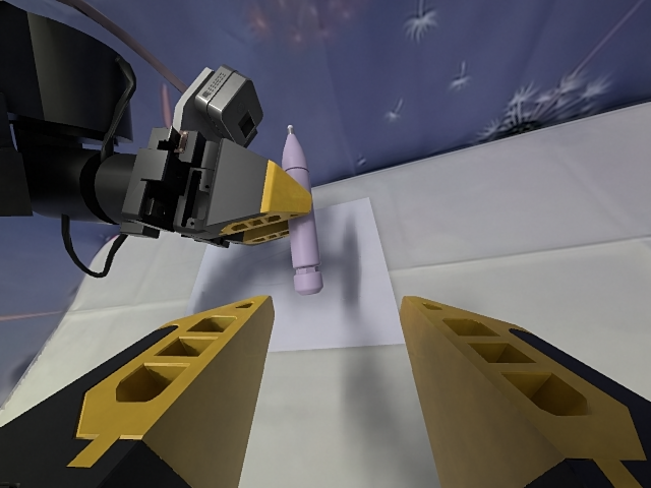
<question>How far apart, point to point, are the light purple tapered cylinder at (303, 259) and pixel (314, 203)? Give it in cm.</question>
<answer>21.8 cm.</answer>
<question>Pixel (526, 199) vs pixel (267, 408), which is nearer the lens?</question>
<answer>Pixel (267, 408).</answer>
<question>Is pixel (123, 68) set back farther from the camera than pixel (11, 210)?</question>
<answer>Yes.</answer>
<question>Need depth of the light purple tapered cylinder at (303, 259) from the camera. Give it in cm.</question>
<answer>15.2 cm.</answer>
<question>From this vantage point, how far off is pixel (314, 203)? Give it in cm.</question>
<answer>35.6 cm.</answer>
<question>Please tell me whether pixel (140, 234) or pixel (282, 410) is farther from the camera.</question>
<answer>Pixel (282, 410).</answer>
